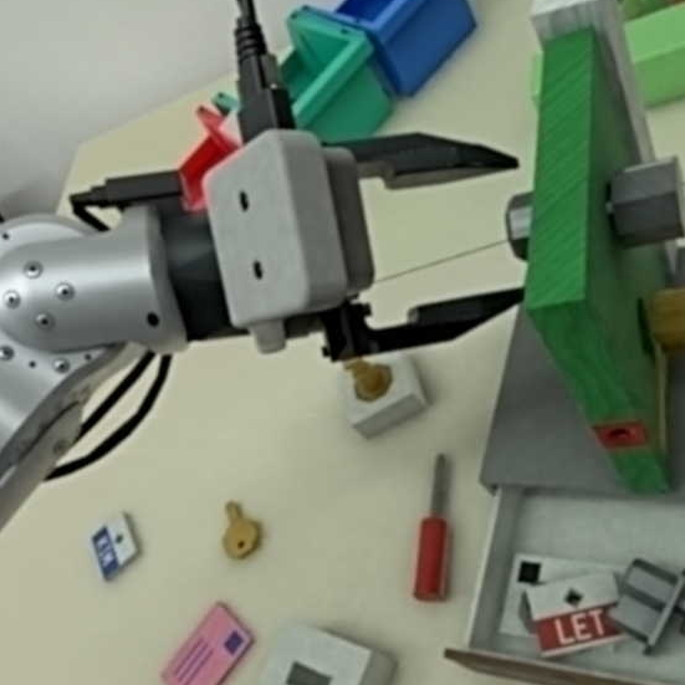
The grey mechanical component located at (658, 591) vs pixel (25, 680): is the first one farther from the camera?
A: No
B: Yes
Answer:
A
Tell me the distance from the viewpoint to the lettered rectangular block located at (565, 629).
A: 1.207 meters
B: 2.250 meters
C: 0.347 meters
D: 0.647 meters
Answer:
C
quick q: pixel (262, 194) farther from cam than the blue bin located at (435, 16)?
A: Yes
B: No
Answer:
B
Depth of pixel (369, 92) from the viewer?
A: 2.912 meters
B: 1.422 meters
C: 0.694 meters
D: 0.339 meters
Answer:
C
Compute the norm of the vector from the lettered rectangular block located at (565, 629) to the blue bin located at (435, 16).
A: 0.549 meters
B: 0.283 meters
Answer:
A
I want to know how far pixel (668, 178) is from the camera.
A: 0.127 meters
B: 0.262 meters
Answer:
B
